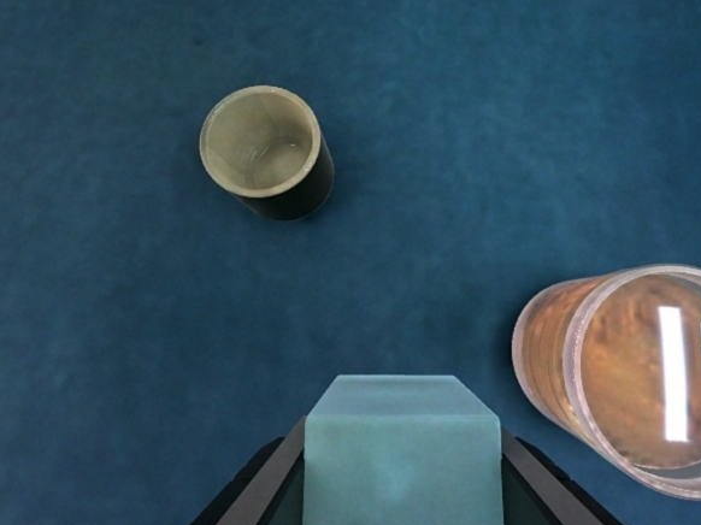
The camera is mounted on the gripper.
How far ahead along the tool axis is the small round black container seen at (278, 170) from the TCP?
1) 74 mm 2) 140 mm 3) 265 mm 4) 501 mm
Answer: 1
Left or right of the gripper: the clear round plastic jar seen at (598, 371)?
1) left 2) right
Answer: 2
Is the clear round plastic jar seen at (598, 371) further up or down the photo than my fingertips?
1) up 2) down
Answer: 1
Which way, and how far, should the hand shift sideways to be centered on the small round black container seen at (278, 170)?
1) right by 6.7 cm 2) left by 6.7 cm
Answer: 2
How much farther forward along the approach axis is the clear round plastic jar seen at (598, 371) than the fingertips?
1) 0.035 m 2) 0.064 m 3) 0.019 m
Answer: 1
